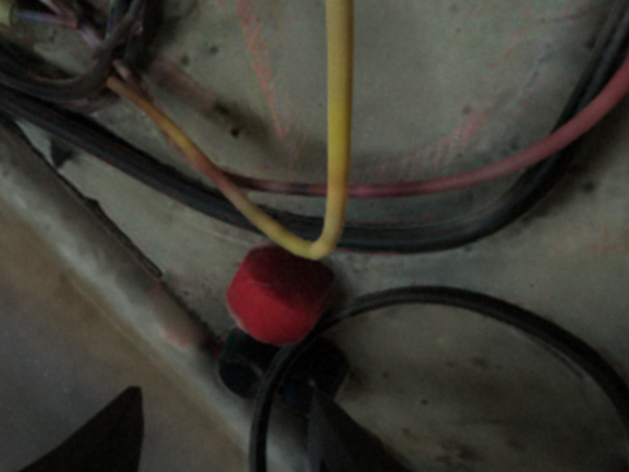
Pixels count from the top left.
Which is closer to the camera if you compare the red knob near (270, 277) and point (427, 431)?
The red knob near (270, 277)
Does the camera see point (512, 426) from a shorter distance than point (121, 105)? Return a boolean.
False
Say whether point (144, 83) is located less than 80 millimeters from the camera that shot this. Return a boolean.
False
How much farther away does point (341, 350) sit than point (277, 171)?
Approximately 26 millimeters
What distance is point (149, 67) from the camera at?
Approximately 122 millimeters
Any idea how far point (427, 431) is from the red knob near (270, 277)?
Approximately 84 millimeters
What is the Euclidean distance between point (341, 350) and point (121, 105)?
Approximately 103 millimeters
